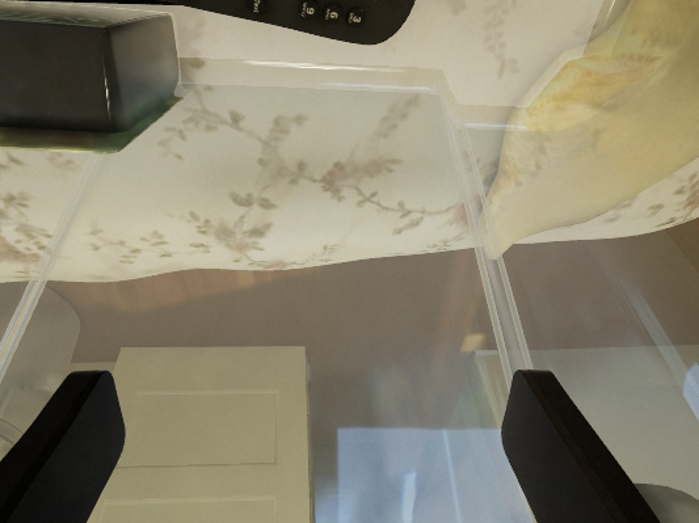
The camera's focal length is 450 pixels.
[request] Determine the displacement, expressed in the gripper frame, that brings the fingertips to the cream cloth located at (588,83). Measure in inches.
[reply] 5.6 inches to the right, then 2.2 inches up, then 6.3 inches forward.
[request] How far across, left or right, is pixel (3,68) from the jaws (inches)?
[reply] 4.6 inches to the left.
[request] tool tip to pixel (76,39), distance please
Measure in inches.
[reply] 5.8 inches.
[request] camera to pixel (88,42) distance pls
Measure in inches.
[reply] 6.4 inches.
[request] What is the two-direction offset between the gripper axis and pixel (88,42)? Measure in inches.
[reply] 3.3 inches to the left, then 2.9 inches up.
